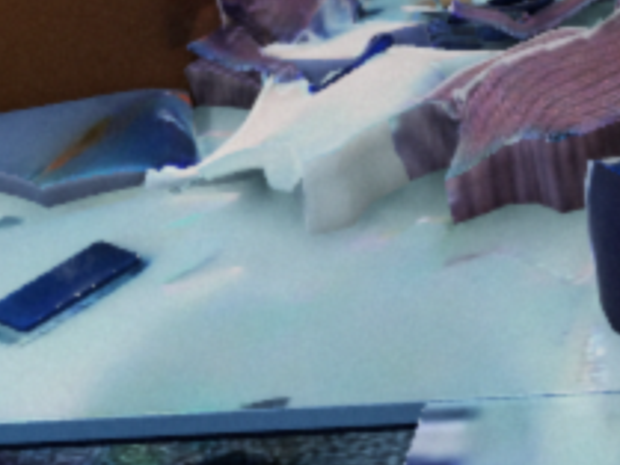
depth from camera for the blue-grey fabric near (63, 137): 4.10 metres
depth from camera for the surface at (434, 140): 3.94 metres
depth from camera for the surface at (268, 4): 4.18 metres
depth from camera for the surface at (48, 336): 3.82 metres
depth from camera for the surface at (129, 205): 4.01 metres
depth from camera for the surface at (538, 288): 3.72 metres
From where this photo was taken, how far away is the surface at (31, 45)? 4.16 metres
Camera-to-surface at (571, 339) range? 3.63 metres
